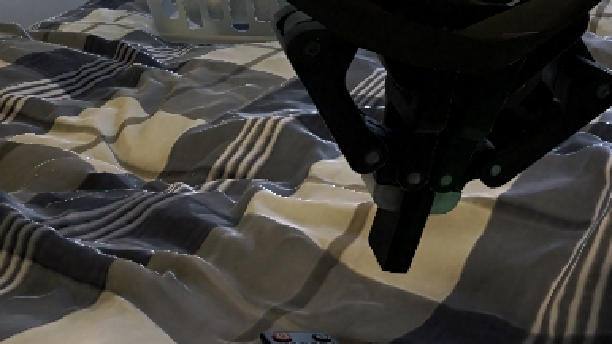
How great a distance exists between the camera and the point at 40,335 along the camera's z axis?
1.389 ft

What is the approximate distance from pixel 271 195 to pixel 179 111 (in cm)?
23.9

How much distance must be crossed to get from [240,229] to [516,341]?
19.3 centimetres

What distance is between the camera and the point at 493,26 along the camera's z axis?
0.12m

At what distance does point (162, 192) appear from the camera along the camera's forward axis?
59.9 cm

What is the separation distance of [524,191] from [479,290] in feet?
0.27

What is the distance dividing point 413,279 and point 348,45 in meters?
0.27

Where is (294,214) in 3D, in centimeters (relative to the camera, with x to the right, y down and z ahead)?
(-0.8, 2.9, 55.3)

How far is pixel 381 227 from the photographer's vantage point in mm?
315

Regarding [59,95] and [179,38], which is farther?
[179,38]

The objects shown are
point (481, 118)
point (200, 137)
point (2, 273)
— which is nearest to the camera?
point (481, 118)

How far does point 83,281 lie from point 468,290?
0.22m

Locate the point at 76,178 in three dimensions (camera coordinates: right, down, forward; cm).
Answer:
(-17.9, 0.5, 63.7)

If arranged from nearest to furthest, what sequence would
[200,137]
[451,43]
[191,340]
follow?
[451,43]
[191,340]
[200,137]

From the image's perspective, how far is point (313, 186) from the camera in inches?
23.21

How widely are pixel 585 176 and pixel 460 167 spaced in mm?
258

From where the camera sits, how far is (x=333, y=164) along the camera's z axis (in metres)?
0.62

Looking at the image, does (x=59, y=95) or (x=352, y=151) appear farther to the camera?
(x=59, y=95)

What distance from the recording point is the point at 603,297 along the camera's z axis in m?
0.43

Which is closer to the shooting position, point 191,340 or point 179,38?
point 191,340

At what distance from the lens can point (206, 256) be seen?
0.52 meters

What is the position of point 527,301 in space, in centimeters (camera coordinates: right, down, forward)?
(12.4, 7.3, 46.0)

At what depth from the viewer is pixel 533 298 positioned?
459 millimetres
